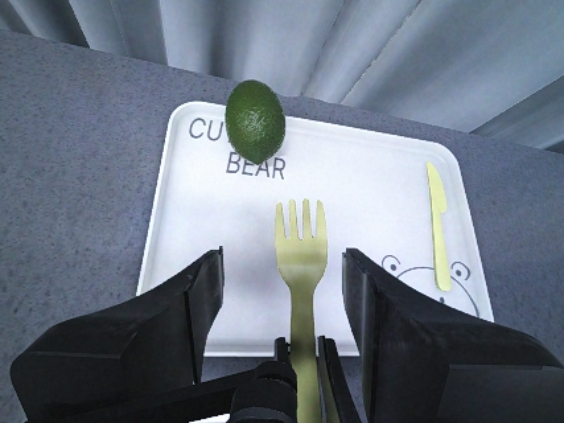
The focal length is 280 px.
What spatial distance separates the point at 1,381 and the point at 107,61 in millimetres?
326

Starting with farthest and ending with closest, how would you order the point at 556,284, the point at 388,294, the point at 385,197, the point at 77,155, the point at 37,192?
1. the point at 556,284
2. the point at 385,197
3. the point at 77,155
4. the point at 37,192
5. the point at 388,294

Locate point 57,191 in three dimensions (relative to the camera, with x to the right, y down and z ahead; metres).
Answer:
(-0.217, -0.020, 0.260)

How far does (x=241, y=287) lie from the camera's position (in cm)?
27.1

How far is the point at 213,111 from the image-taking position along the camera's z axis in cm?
32.0

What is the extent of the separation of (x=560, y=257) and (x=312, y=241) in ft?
1.446

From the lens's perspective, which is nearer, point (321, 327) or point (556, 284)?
point (321, 327)

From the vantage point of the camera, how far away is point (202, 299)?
8.9 centimetres

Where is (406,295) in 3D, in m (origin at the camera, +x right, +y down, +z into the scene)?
(0.030, 0.020, 0.069)

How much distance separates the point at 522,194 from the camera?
1.360 feet

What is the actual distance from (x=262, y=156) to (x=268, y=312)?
6.14 inches

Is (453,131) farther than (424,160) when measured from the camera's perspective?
Yes

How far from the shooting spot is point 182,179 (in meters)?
0.291

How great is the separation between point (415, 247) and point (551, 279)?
0.202 meters

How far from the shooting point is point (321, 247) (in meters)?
0.146

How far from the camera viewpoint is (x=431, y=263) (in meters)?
0.335

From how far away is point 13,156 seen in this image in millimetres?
259
